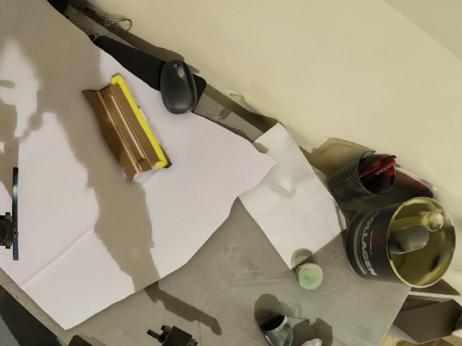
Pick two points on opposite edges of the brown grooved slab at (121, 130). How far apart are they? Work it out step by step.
Real span ≈ 7.6 cm
Endpoints: (104, 140), (145, 118)
Span in pixels = √((145 - 104)² + (140 - 118)²) = 47 px
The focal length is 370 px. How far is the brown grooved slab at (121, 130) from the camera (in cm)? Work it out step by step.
Depth = focal length × real span / span in pixels = 370 × 7.6 / 47 = 59.8 cm
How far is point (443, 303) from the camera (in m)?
0.66
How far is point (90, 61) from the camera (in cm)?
63.4
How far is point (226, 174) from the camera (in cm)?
57.7
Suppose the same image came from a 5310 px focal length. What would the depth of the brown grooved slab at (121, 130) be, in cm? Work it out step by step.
Depth = focal length × real span / span in pixels = 5310 × 7.6 / 47 = 858.6 cm
